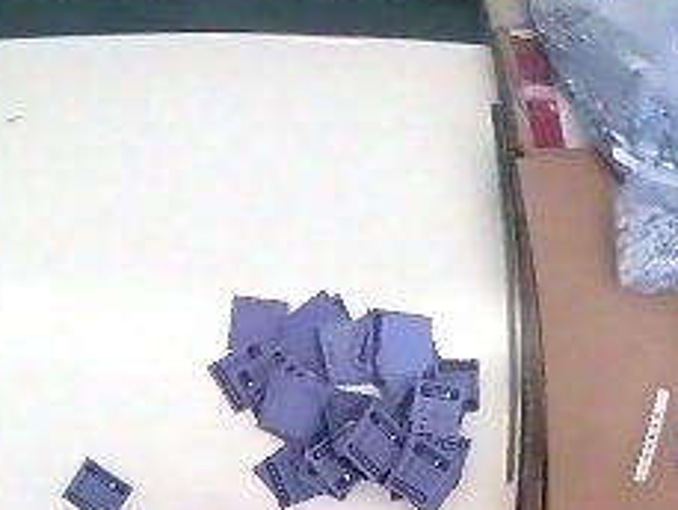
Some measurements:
Depth estimate for the brown cardboard sheet located at [584, 363], please. Tell me briefly.
=> The depth is 0.314 meters.
Depth estimate for the point at [424, 458], please. Tell me briefly.
=> The depth is 0.292 meters.
Depth estimate for the point at [125, 375], please. Tell me briefly.
=> The depth is 0.289 meters.
Depth estimate for the point at [87, 303], please. Tell me briefly.
=> The depth is 0.290 meters.
Depth estimate for the point at [336, 327], please. Tell me briefly.
=> The depth is 0.310 meters.
Depth estimate for the point at [111, 286], please. Tell me briefly.
=> The depth is 0.294 meters.
Where along the depth axis is the point at [202, 226], counting from the camera? Tell me briefly.
=> It's about 0.307 meters away.
If you stretched a string from the point at [87, 303] straight to the point at [111, 286], how long would it be? Tell me briefly.
=> That's roughly 0.018 meters.
